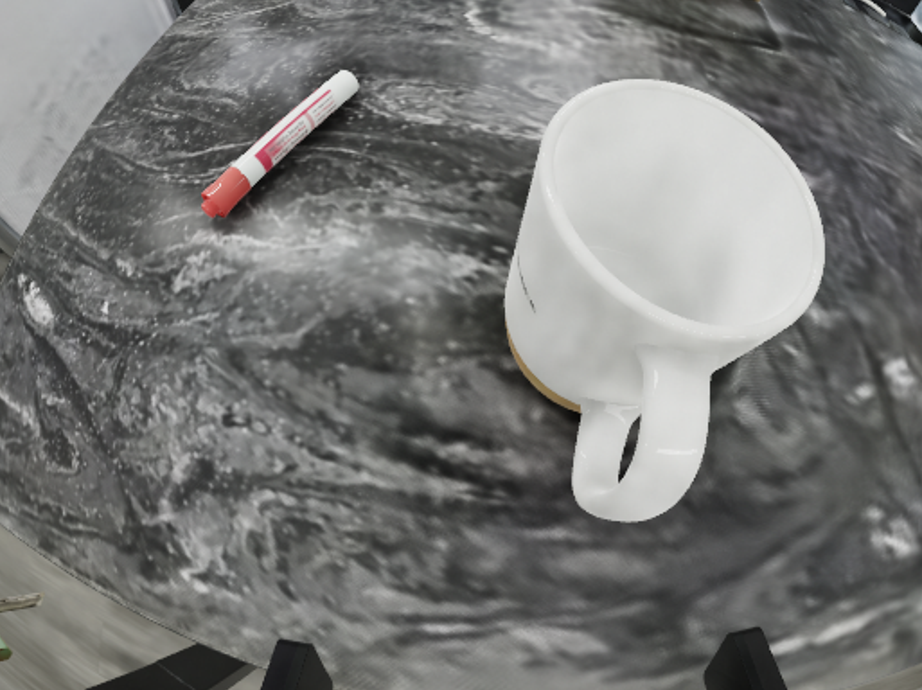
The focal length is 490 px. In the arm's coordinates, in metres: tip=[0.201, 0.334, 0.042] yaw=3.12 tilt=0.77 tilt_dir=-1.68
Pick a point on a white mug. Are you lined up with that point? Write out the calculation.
White mug: pixel (611, 270)
Going straight down, the gripper lands at: (488, 576)
Gap right in the picture ≈ 0.054 m
Gap up in the picture ≈ 0.130 m
Picture right, in the arm's axes = (cos(yaw), sin(yaw)) = (cos(3.12), sin(3.12)) = (-1.000, 0.022)
Picture up, in the arm's axes = (-sin(yaw), cos(yaw)) = (-0.022, -1.000)
Move = gap right · picture right + gap up · picture up = 0.054 · (-1.000, 0.022) + 0.130 · (-0.022, -1.000) = (-0.057, -0.129) m
Goal = tip + move = (0.201, 0.334) + (-0.057, -0.129) = (0.144, 0.205) m
Distance to move = √((-0.057)² + (-0.129)²) = 0.141 m
Lined up (within 0.02 m)? 0.141 ≥ 0.02, so no
